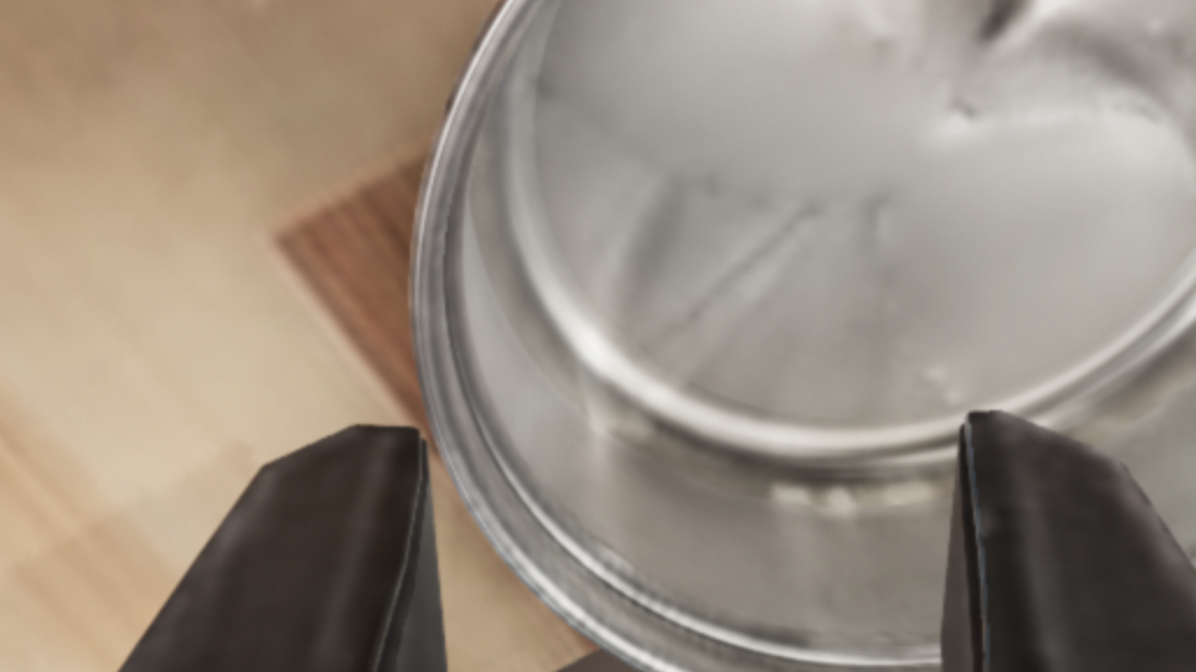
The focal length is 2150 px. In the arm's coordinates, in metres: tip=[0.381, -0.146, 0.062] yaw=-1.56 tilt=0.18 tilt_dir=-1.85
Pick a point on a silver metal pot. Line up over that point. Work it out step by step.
Silver metal pot: at (819, 202)
Where the gripper would land: (600, 155)
Gap right in the picture ≈ 0.022 m
Gap up in the picture ≈ -0.007 m
Picture right, in the arm's axes = (cos(yaw), sin(yaw)) = (cos(-1.56), sin(-1.56)) = (0.011, -1.000)
Picture up, in the arm's axes = (-sin(yaw), cos(yaw)) = (1.000, 0.011)
Move = gap right · picture right + gap up · picture up = 0.022 · (0.011, -1.000) + (-0.007) · (1.000, 0.011) = (-0.007, -0.022) m
Target = tip + move = (0.381, -0.146) + (-0.007, -0.022) = (0.374, -0.168) m
Distance to move = √((-0.007)² + (-0.022)²) = 0.023 m
Already lined up (within 0.02 m)? 0.023 ≥ 0.02, so no
